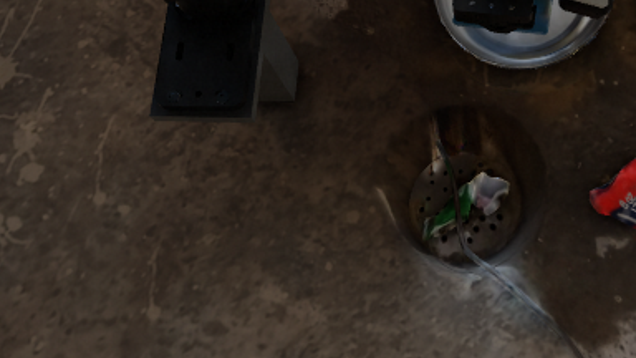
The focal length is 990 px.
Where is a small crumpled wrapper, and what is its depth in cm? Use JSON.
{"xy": [477, 191], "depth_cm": 97.6}
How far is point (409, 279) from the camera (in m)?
0.909
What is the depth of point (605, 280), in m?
0.887
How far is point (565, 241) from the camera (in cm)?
90.6
